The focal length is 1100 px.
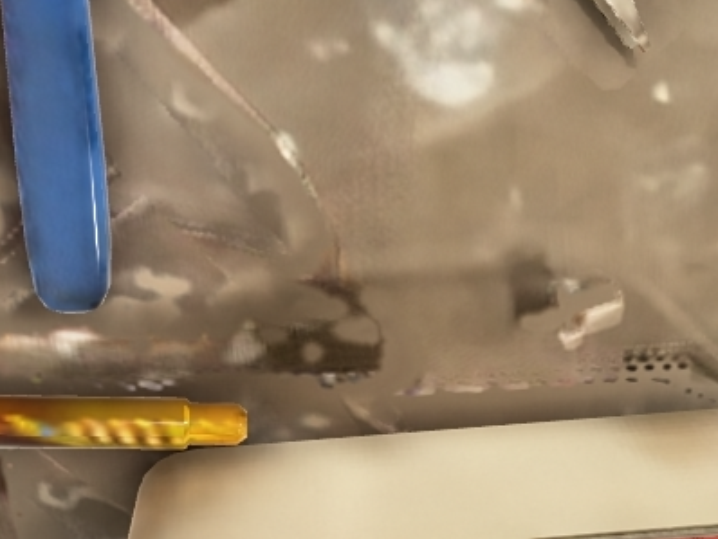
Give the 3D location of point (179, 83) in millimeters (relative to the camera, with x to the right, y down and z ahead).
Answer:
(-33, -34, 202)

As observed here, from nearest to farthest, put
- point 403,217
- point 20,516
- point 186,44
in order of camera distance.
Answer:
point 186,44 → point 403,217 → point 20,516

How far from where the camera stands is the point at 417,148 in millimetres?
213

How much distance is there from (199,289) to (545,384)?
7.8 centimetres

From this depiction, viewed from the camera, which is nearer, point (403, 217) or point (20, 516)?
point (403, 217)

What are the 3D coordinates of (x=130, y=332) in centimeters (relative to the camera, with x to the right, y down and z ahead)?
(-4.7, 1.3, 22.7)

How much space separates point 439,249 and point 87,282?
0.229ft

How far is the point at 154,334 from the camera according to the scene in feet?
0.75

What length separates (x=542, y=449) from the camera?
234 millimetres

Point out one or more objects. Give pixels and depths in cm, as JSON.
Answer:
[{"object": "blue handled knife", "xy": [47, 38], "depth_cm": 18.6}]

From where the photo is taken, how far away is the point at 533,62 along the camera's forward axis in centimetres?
20.6

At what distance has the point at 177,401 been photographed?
0.757 feet

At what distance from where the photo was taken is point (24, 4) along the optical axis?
0.18 m

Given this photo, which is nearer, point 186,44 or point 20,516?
point 186,44

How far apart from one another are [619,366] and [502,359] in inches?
1.03

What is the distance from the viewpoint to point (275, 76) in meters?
0.20

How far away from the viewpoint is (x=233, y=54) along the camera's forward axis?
7.90 inches

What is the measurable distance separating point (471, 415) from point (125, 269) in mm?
82
